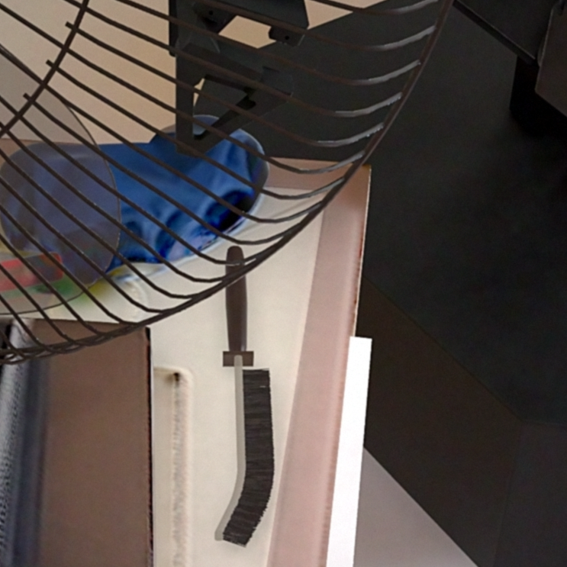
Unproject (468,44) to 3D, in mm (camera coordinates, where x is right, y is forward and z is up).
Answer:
(191, 1445, 248)

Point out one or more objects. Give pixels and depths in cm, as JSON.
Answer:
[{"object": "long handled cleaning brush", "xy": [257, 437], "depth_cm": 75.1}]

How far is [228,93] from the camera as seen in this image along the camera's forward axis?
1.377m

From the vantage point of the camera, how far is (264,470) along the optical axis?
0.731 meters

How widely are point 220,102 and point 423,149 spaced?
0.899 meters

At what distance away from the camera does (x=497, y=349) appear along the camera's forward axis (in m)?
1.118

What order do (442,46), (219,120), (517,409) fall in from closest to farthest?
1. (219,120)
2. (517,409)
3. (442,46)

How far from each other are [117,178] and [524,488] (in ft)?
1.476

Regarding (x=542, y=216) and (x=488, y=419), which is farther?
(x=542, y=216)

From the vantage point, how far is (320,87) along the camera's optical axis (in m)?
1.386

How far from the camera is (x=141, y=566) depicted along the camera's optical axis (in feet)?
2.153

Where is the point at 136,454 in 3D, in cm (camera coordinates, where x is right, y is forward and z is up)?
(-7.6, 70.7, -8.8)

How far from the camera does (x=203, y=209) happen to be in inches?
34.36

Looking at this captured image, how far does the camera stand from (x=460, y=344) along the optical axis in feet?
3.679

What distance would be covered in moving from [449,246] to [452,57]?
296 millimetres

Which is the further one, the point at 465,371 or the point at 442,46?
the point at 442,46

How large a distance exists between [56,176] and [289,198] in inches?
3.05

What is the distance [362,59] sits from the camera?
1.423m
